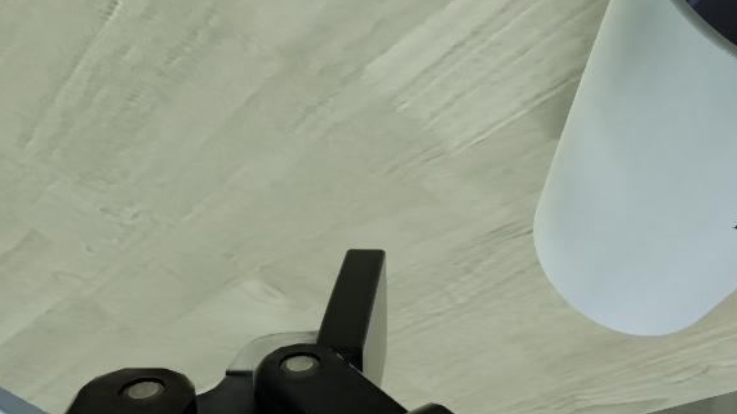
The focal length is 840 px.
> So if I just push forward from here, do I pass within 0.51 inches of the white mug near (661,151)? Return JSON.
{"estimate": false}
